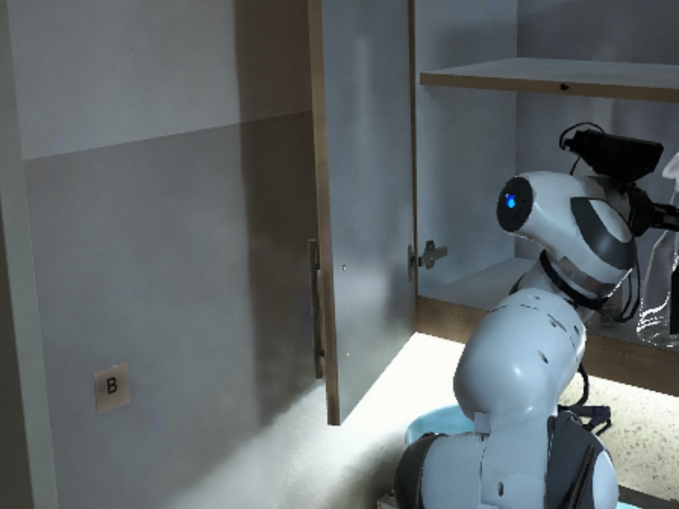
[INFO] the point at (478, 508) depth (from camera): 1.0 m
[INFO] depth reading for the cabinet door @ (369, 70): 1.6 m
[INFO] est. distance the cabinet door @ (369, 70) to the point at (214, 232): 0.3 m
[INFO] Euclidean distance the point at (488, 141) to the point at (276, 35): 0.5 m
